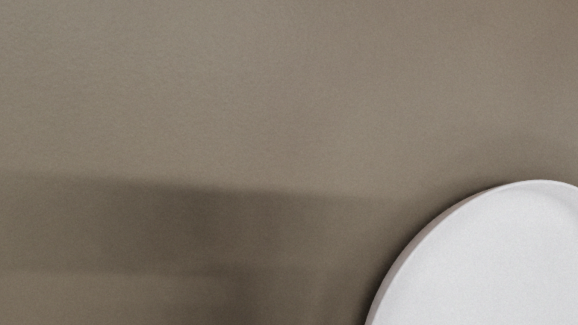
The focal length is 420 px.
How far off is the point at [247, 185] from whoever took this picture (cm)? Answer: 17.6 centimeters
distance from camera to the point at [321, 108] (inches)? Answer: 7.1 inches
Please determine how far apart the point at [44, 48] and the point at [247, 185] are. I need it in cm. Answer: 8.4 centimeters
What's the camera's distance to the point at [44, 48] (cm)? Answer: 15.2 centimeters
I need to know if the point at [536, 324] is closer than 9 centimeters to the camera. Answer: no
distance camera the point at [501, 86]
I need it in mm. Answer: 206 millimeters
